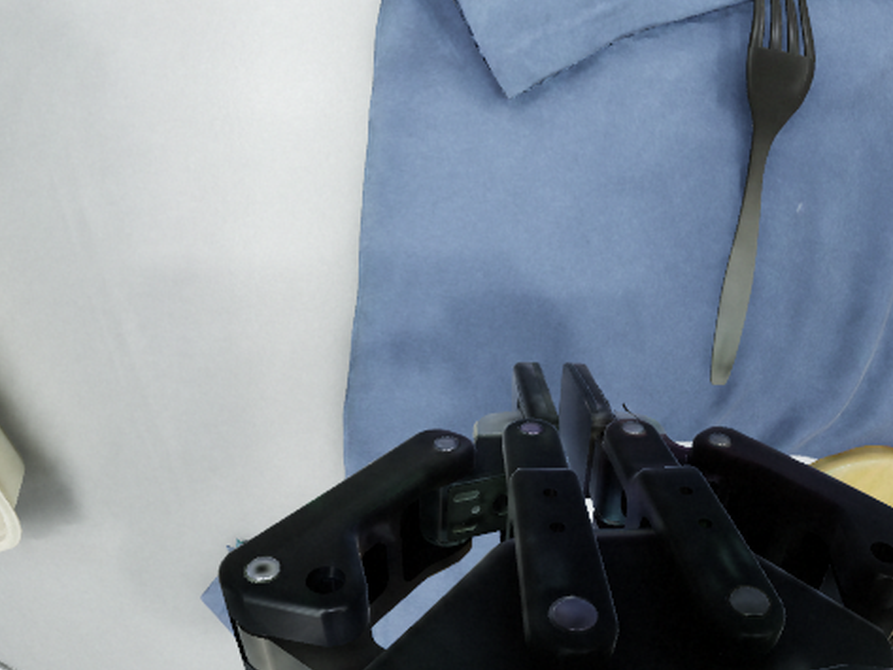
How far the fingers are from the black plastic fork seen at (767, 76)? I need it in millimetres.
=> 139 mm
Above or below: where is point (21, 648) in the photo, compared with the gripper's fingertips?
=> Below
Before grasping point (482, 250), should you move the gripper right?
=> No
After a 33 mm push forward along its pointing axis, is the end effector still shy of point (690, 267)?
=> Yes
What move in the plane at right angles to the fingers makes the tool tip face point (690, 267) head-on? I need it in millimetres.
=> 69 mm right and 23 mm up
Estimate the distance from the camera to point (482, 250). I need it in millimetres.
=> 235 mm
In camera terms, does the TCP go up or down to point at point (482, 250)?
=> Up
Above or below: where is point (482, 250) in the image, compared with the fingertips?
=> Above
